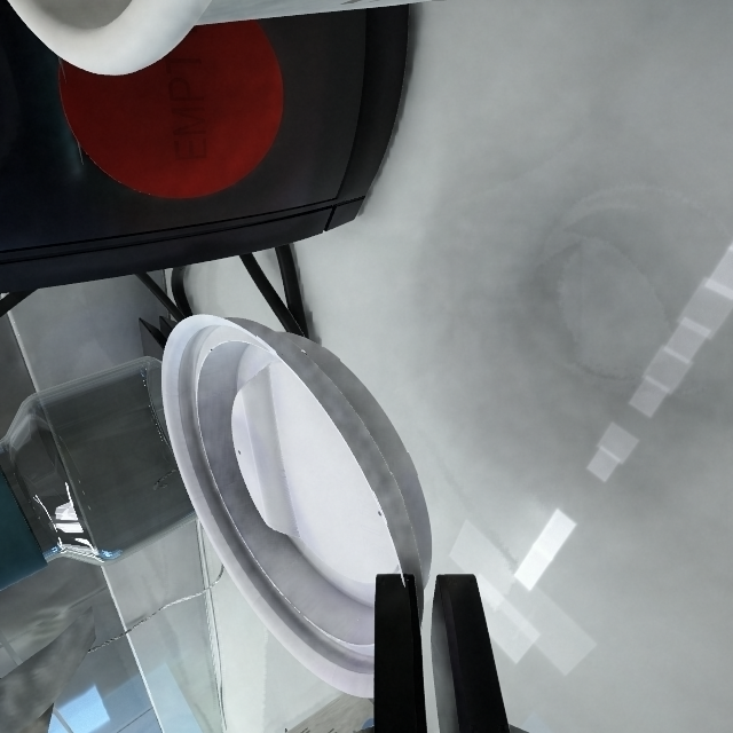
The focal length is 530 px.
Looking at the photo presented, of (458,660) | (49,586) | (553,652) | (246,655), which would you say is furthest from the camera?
(246,655)

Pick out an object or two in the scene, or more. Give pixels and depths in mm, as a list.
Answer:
- coffee lid (276, 517): 149 mm
- black coffee grinder (53, 267): 135 mm

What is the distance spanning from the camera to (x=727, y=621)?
0.14 metres

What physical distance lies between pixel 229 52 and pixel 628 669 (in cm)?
22.0

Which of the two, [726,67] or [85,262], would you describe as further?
[85,262]

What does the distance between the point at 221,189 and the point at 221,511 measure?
94mm

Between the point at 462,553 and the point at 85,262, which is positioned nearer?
the point at 85,262

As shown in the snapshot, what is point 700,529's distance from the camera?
14.1cm

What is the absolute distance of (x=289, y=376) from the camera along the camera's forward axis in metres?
0.13

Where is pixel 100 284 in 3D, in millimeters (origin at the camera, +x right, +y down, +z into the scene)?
(-185, -57, 364)

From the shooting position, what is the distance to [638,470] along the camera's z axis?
149mm

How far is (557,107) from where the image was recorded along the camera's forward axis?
0.429ft

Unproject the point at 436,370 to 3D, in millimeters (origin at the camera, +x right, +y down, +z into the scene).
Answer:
(27, 2, 199)

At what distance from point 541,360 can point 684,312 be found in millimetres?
44

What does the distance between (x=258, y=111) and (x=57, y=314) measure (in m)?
0.29

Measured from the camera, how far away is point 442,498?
0.22 metres

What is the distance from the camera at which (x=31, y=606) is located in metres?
0.53

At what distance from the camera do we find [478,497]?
0.21 meters
